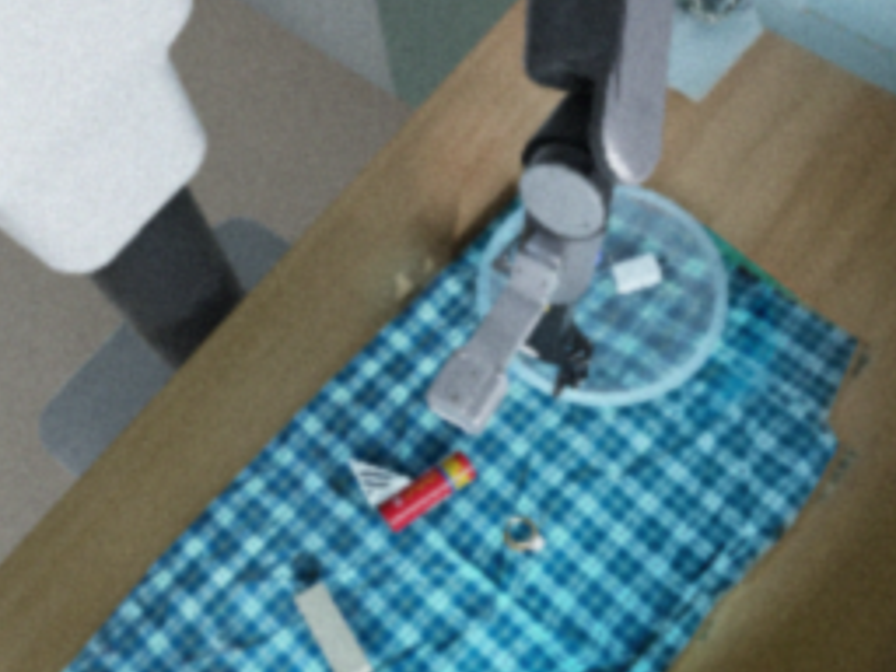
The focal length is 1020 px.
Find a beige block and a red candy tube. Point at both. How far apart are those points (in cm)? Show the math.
Beige block: at (323, 614), depth: about 86.7 cm
Red candy tube: at (460, 474), depth: about 89.3 cm
Difference across the image: about 16.4 cm
Depth difference = 89.3 - 86.7 = 2.6 cm
Total distance = sqrt(difference across the image^2 + depth difference^2) = sqrt(16.4^2 + 2.6^2) = 16.6 cm
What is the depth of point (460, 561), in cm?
89.1
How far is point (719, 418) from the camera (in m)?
0.92
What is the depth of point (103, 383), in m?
1.53
